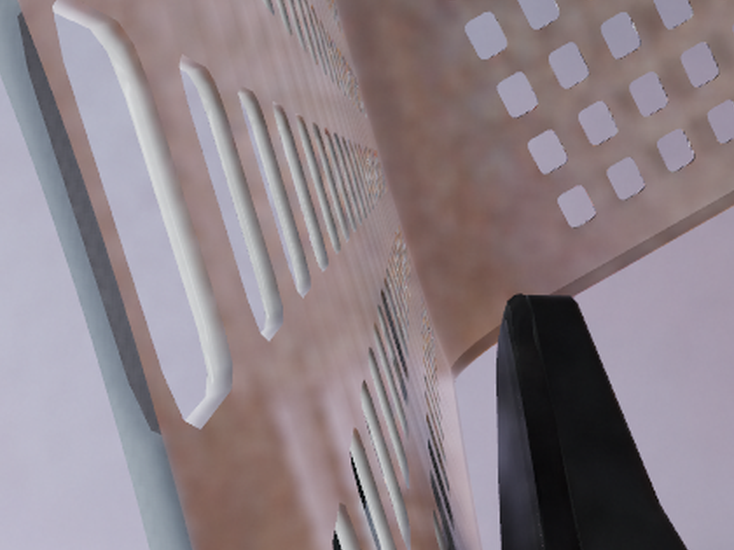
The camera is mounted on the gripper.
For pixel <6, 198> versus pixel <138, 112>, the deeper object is pixel <6, 198>.
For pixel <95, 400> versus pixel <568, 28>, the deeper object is pixel <95, 400>.
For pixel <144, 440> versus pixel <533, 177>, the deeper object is pixel <533, 177>.
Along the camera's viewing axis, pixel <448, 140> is 22.7 centimeters out.
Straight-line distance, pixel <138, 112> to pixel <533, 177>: 21.3 centimeters.
